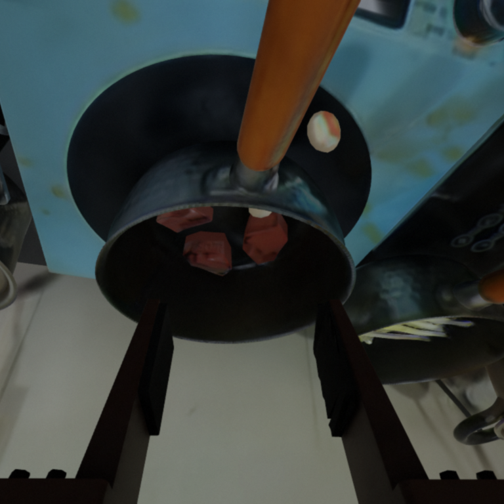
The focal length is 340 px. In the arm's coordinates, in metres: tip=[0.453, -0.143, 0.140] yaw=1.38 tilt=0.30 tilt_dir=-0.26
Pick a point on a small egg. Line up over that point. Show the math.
Small egg: pixel (321, 135)
Where the gripper would land: (243, 183)
Gap right in the picture ≈ 0.051 m
Gap up in the picture ≈ -0.009 m (as if seen from straight overhead; perspective puts the point's pixel above the landing spot)
Picture right, in the arm's axes = (cos(yaw), sin(yaw)) = (cos(1.38), sin(1.38)) = (0.190, 0.982)
Picture up, in the arm's axes = (-sin(yaw), cos(yaw)) = (-0.982, 0.190)
Move = gap right · picture right + gap up · picture up = 0.051 · (0.190, 0.982) + (-0.009) · (-0.982, 0.190) = (0.019, 0.048) m
Goal = tip + move = (0.453, -0.143) + (0.019, 0.048) = (0.472, -0.095) m
Length of the move = √(0.019² + 0.048²) = 0.052 m
Lined up before moving (within 0.02 m)? 0.052 ≥ 0.02, so no
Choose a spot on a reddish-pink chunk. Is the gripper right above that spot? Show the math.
Reddish-pink chunk: pixel (209, 247)
Where the gripper would land: (243, 183)
Gap right in the picture ≈ -0.027 m
Gap up in the picture ≈ -0.119 m
Picture right, in the arm's axes = (cos(yaw), sin(yaw)) = (cos(1.38), sin(1.38)) = (0.190, 0.982)
Picture up, in the arm's axes = (-sin(yaw), cos(yaw)) = (-0.982, 0.190)
Move = gap right · picture right + gap up · picture up = -0.027 · (0.190, 0.982) + (-0.119) · (-0.982, 0.190) = (0.112, -0.049) m
Goal = tip + move = (0.453, -0.143) + (0.112, -0.049) = (0.565, -0.192) m
Length of the move = √(0.112² + (-0.049)²) = 0.122 m
Lined up (within 0.02 m)? 0.122 ≥ 0.02, so no
